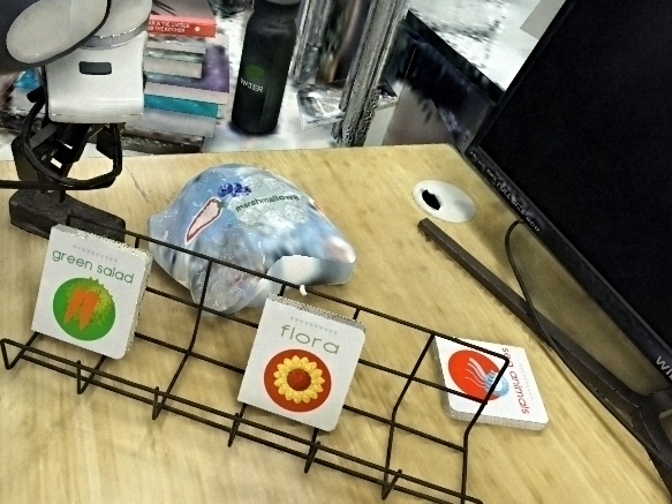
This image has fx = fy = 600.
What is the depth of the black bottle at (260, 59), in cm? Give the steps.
Real span ≈ 7.8 cm
Opposite edges: (240, 55), (290, 65)
Apparent span = √((290 − 240)² + (65 − 55)²) = 51 px
Depth = focal length × real span / apparent span = 600 × 7.8 / 51 = 91.8 cm
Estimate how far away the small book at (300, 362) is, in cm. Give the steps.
Real span ≈ 10.2 cm
Opposite edges: (283, 416), (319, 309)
Apparent span = √((319 − 283)² + (416 − 309)²) = 113 px
Depth = focal length × real span / apparent span = 600 × 10.2 / 113 = 54.2 cm
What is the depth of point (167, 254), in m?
0.626
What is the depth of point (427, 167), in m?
0.928
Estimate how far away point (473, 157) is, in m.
0.825
